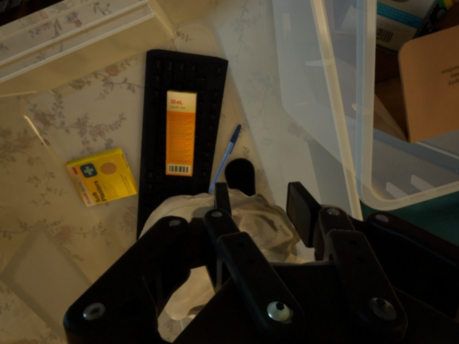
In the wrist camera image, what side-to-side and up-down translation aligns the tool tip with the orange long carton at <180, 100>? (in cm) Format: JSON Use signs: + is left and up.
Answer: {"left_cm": 6.8, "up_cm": 3.1}
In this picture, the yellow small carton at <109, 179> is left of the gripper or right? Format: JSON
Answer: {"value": "left"}
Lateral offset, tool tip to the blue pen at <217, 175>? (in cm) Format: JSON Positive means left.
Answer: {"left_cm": 0.9}
